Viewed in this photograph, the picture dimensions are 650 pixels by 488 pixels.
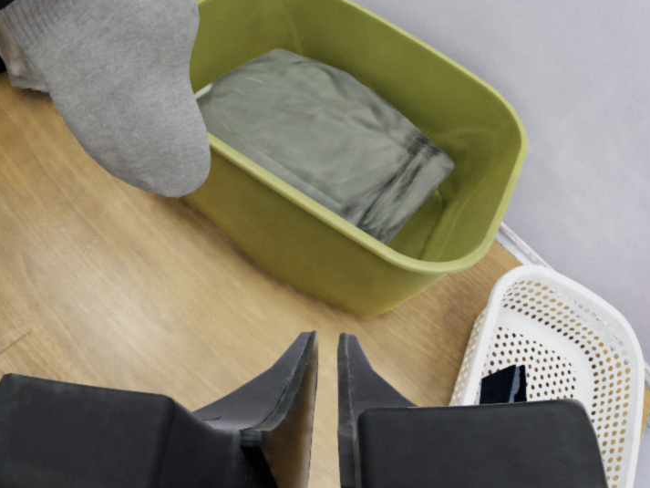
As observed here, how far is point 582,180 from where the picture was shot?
508mm

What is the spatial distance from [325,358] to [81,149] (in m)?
0.39

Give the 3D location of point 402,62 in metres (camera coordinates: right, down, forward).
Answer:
(0.090, -0.217, 0.516)

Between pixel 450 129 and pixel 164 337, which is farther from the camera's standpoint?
pixel 450 129

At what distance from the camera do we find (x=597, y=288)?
587mm

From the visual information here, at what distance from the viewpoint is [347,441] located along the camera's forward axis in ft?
0.22

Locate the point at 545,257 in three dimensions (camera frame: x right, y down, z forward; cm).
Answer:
(32.4, 1.9, 62.4)

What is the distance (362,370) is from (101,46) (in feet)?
0.62

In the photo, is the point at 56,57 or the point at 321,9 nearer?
the point at 56,57

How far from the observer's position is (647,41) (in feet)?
1.16

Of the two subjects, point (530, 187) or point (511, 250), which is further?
point (511, 250)

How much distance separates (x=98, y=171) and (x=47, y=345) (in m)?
0.21

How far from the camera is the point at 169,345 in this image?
17.11 inches

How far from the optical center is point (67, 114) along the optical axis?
0.682 ft

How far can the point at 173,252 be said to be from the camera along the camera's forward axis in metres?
0.48

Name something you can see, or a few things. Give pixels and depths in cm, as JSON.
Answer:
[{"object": "white perforated basket", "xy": [494, 310], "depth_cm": 43.9}]

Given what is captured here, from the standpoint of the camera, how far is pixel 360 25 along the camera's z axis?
1.664 ft

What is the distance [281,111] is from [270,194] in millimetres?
163
